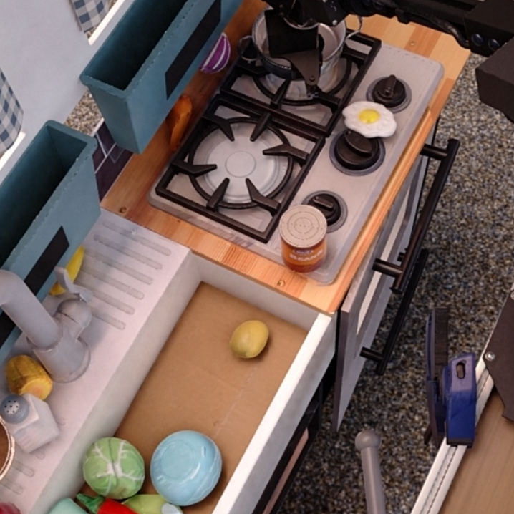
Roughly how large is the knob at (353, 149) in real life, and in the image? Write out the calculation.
Actual size ≈ 4.8 cm
Opposite edges: (335, 144), (379, 158)
Apparent size = √((379 - 335)² + (158 - 144)²) = 46 px
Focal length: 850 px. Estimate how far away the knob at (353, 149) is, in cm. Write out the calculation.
Depth = focal length × actual size / apparent size = 850 × 4.8 / 46 = 88.7 cm
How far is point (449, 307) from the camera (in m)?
1.374
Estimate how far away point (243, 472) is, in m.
0.783
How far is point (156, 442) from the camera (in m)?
0.889
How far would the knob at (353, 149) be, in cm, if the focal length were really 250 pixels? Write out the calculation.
Depth = focal length × actual size / apparent size = 250 × 4.8 / 46 = 26.1 cm
